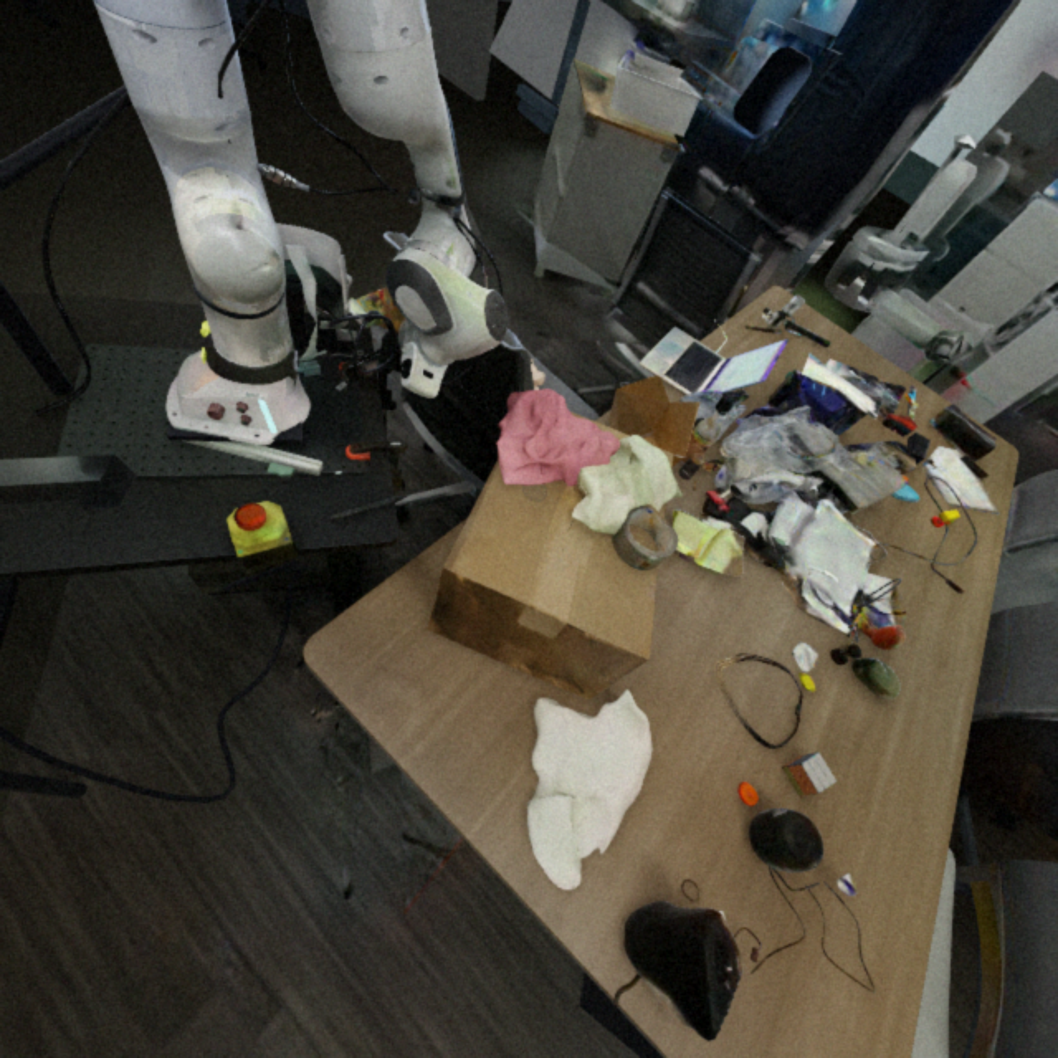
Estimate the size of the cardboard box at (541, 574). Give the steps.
True size ≈ 34.4 cm
Edges: (458, 538), (652, 624)
Apparent size = sqrt((652 - 458)^2 + (624 - 538)^2) = 212 px
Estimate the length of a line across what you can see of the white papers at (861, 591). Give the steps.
True size ≈ 33.5 cm
Edges: (799, 543), (904, 624)
Apparent size = sqrt((904 - 799)^2 + (624 - 543)^2) = 133 px
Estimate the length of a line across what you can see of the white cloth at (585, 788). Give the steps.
True size ≈ 18.6 cm
Edges: (537, 785), (639, 792)
Apparent size = sqrt((639 - 537)^2 + (792 - 785)^2) = 102 px
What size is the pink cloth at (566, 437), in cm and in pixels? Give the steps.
True size ≈ 21.8 cm
Edges: (499, 437), (614, 437)
Apparent size = 614 - 499 = 115 px
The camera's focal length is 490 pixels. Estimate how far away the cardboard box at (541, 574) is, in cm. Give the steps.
Depth = focal length * true size / apparent size = 490 * 34.4 / 212 = 79.5 cm
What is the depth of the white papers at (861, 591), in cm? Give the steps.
Depth = focal length * true size / apparent size = 490 * 33.5 / 133 = 123.4 cm
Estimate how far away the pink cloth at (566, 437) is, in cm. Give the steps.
Depth = focal length * true size / apparent size = 490 * 21.8 / 115 = 92.9 cm
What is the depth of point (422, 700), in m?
0.883
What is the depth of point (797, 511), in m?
1.338
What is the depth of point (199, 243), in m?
0.537
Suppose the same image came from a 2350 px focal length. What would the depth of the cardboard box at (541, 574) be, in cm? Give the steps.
Depth = focal length * true size / apparent size = 2350 * 34.4 / 212 = 381.3 cm
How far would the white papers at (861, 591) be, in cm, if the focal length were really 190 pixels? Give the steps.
Depth = focal length * true size / apparent size = 190 * 33.5 / 133 = 47.9 cm
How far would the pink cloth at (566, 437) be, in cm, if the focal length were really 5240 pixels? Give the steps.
Depth = focal length * true size / apparent size = 5240 * 21.8 / 115 = 993.3 cm
